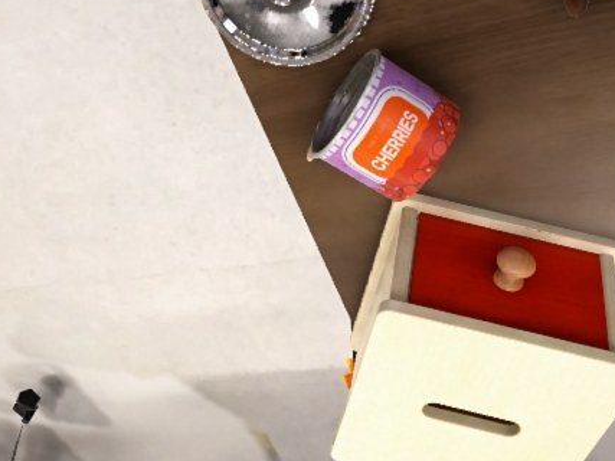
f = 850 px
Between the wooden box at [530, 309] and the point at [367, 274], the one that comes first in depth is the wooden box at [530, 309].
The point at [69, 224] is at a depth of 162.8 cm.
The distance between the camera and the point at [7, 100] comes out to 146.2 cm.
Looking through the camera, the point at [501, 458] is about 52.9 cm away.
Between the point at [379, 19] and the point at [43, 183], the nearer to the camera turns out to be the point at [379, 19].
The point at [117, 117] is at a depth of 144.4 cm.
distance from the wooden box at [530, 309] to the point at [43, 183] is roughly 125.0 cm
